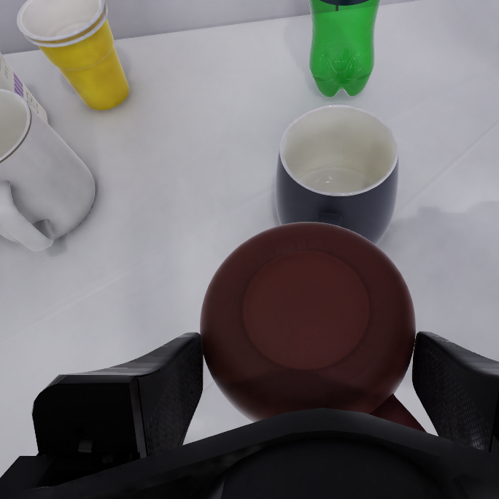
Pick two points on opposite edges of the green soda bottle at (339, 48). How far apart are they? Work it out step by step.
Physical size: about 5.8 cm
Endpoints: (310, 48), (374, 48)
Size in the image = 374 - 310 = 64 px
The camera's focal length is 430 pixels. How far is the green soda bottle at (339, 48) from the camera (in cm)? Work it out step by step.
Distance from the camera = focal length * physical size / size in the image = 430 * 5.8 / 64 = 39.0 cm
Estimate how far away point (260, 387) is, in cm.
15.5
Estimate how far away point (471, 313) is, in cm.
32.0
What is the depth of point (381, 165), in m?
0.33
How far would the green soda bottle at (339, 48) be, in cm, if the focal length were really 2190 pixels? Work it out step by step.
Distance from the camera = focal length * physical size / size in the image = 2190 * 5.8 / 64 = 198.5 cm
